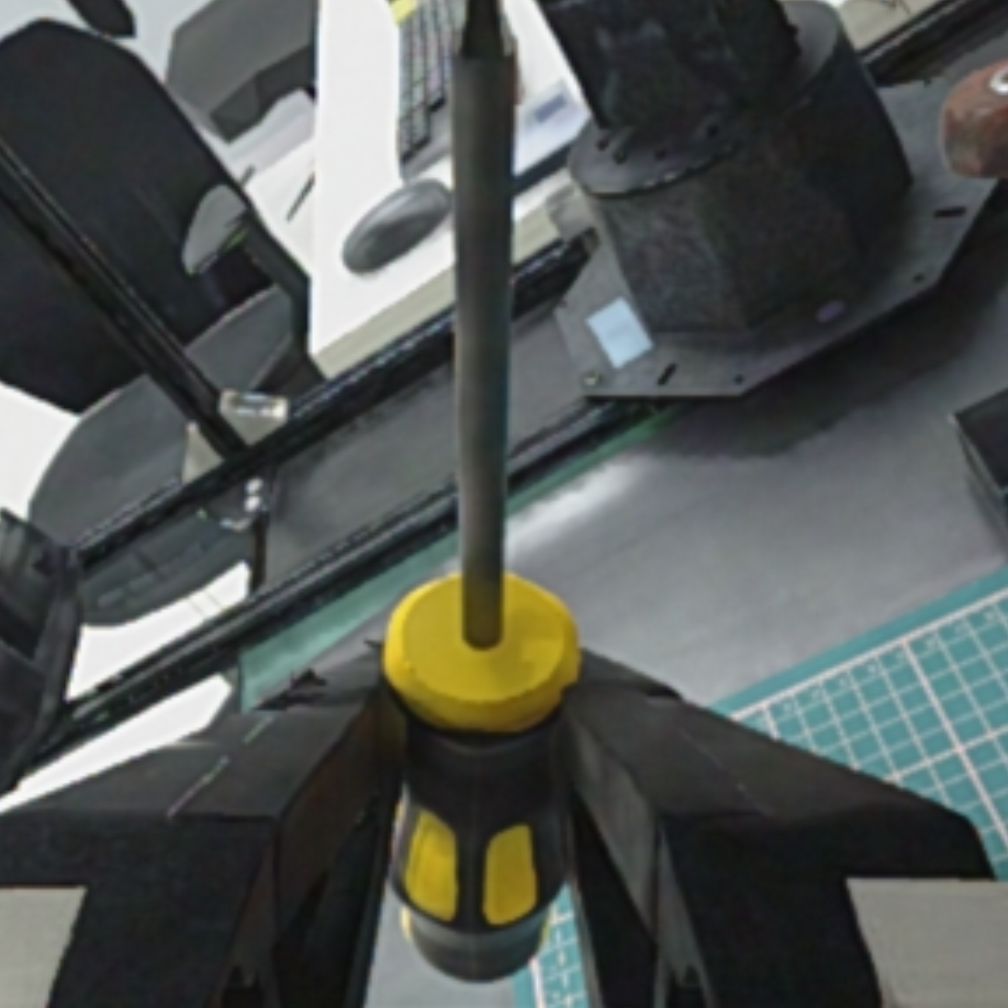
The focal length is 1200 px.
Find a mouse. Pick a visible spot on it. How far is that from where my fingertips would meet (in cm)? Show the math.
Where the fingertips would meet: at (483, 682), depth ≈ 16.5 cm
Mouse: at (383, 229), depth ≈ 86.4 cm
Forward = object depth − fingertip depth = 86.4 − 16.5 = 69.9 cm
Right of the fingertips ≈ -7.2 cm
Down from the fingertips ≈ -32.2 cm
Total distance = √(forward² + right² + down²) = √(69.9² + (-7.2)² + (-32.2)²) = 77.3 cm
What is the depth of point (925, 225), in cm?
49.1
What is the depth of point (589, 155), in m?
0.52
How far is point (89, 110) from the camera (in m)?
1.54
